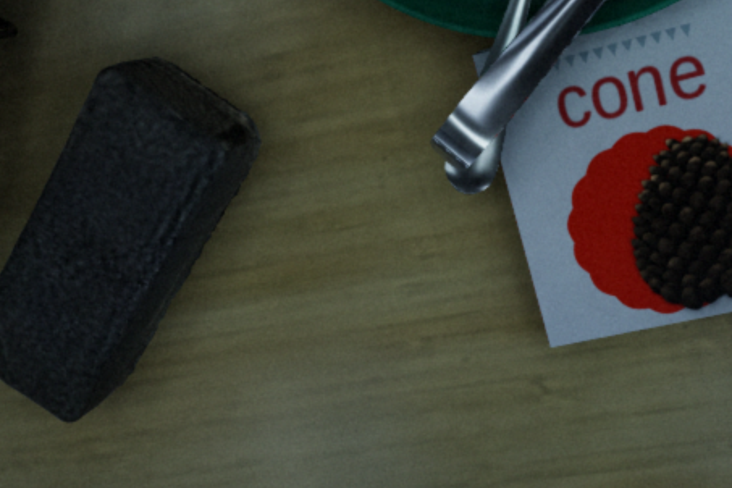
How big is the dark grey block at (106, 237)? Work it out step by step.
True span ~ 12.8 cm
Endpoints: (16, 391), (198, 81)
Span in the image = sqrt((198 - 16)**2 + (391 - 81)**2) = 359 px
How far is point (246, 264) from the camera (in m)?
0.367
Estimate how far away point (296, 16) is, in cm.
33.6
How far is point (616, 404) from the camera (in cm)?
36.0
